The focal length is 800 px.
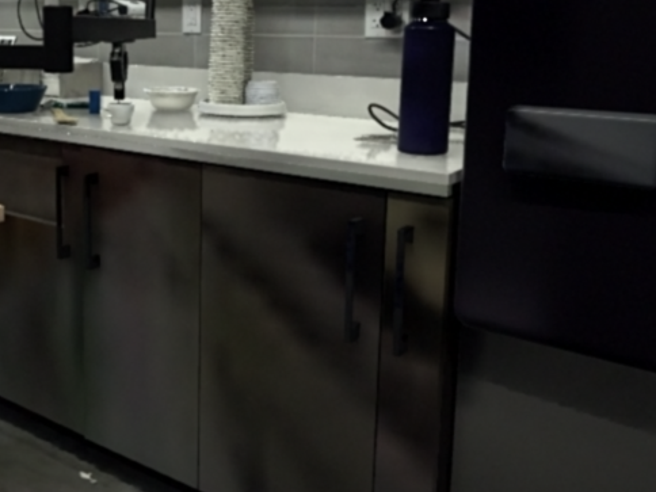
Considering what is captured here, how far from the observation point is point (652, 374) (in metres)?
1.28

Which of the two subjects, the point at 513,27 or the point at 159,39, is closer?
the point at 513,27

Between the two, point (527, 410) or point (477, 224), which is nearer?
point (477, 224)

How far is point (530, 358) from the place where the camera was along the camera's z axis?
1362 mm

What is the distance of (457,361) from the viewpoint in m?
1.46

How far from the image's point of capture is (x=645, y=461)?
1.31 metres

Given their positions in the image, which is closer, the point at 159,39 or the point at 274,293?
the point at 274,293

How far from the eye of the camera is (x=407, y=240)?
4.395ft

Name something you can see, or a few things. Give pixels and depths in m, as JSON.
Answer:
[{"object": "cabinet door", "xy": [313, 428], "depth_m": 1.549}, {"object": "dark blue bottle", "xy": [422, 92], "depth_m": 1.422}]

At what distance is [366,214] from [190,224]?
0.40 metres

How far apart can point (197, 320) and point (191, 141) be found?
372 millimetres

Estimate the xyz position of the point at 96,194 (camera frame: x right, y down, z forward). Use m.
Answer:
(-0.511, -0.112, 1.714)

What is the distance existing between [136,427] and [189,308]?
1.132 feet

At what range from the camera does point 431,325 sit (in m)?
1.38

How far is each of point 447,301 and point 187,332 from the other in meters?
0.57

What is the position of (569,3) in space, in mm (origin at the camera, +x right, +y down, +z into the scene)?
(334, -341, 1142)

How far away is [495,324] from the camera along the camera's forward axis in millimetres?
1310

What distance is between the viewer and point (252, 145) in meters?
1.51
